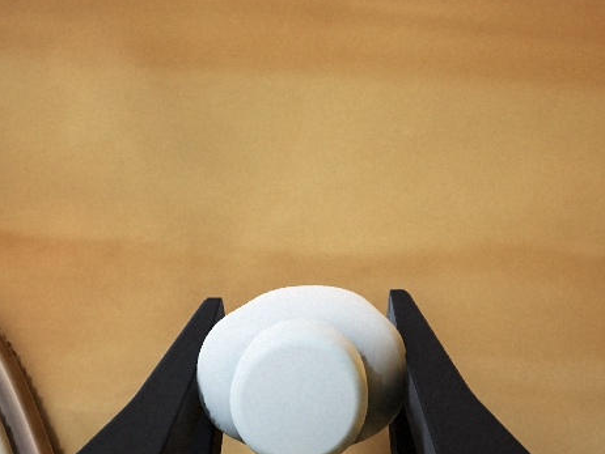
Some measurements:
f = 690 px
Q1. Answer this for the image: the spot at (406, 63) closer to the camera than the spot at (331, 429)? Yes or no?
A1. no

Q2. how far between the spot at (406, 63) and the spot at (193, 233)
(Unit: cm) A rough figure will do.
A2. 7

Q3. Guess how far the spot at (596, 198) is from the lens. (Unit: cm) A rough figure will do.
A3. 17

